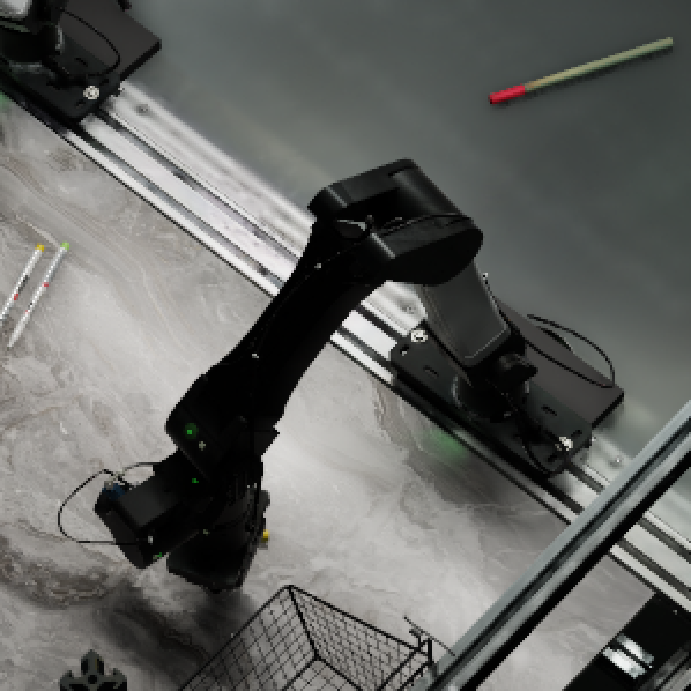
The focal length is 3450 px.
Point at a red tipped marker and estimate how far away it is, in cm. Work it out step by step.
Position in the image: (516, 91)
Edge pixels: (490, 100), (672, 42)
Size in the image = √((672 − 490)² + (100 − 42)²) = 191 px
True size ≈ 19.5 cm
Depth = focal length × true size / size in the image = 3450 × 19.5 / 191 = 352.2 cm
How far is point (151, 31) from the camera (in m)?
3.47
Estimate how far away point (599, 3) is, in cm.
346.3
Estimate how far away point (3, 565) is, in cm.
318.6
